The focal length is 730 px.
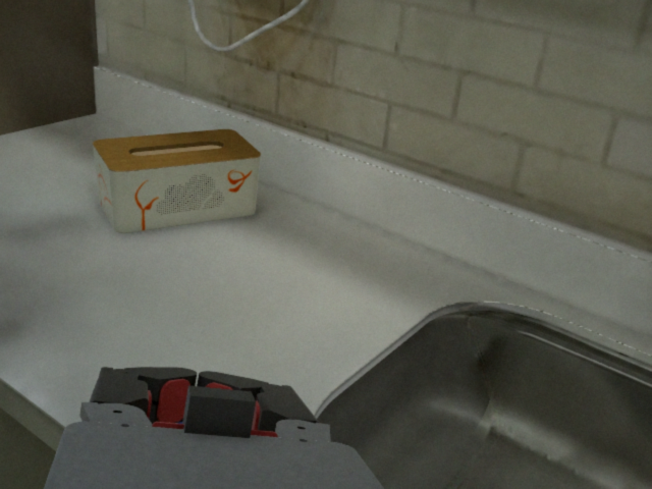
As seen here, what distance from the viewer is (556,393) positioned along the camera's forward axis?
0.93 meters

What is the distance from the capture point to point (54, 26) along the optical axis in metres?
1.32

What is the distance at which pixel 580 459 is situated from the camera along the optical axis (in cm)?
92.1

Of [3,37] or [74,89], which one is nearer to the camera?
[3,37]

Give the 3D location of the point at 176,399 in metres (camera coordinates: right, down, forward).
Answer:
(-0.117, 0.122, 0.573)

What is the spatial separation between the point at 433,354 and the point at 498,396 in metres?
0.11

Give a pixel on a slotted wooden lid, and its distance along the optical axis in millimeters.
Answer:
[124,161], 1004 millimeters

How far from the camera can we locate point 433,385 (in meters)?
0.99

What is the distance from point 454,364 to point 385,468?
17.4 cm

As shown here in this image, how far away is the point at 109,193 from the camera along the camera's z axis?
1.01 meters

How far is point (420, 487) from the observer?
34.57 inches

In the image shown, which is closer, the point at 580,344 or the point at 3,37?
the point at 580,344

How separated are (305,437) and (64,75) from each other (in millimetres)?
1111

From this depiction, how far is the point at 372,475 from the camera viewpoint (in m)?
0.42

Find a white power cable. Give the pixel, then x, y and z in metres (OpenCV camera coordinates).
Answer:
[201, 35], at (-0.183, -0.308, 1.071)

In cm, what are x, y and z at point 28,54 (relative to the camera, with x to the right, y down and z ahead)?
(-53.1, -33.8, 129.8)

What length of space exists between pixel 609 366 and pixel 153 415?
0.58 metres

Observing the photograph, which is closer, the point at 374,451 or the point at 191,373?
the point at 191,373

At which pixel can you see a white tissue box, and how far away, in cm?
(179, 203), 104.1 cm

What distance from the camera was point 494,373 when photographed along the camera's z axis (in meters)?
0.97
